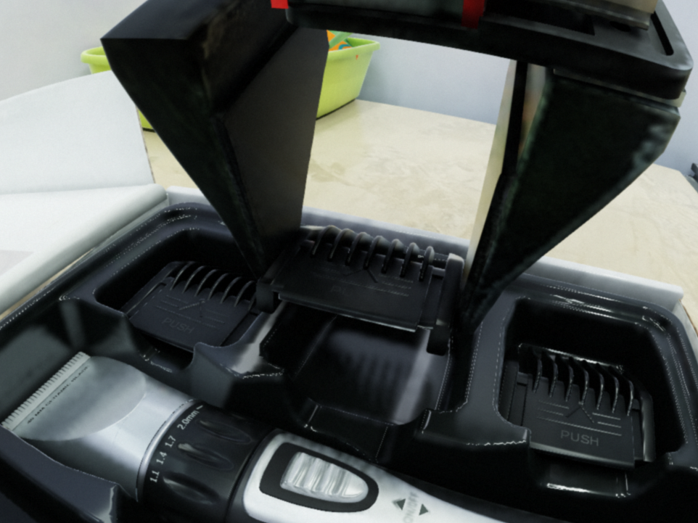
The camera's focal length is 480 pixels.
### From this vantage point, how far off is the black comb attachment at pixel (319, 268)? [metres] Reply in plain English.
That's 0.123 m.

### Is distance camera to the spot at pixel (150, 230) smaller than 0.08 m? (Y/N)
N

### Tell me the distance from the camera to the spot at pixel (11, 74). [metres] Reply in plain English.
Around 0.393 m.

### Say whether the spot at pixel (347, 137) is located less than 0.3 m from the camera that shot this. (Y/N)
N

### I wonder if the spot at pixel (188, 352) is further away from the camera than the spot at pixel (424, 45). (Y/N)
N

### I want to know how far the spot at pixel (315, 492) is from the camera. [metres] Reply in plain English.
Depth: 0.089 m.

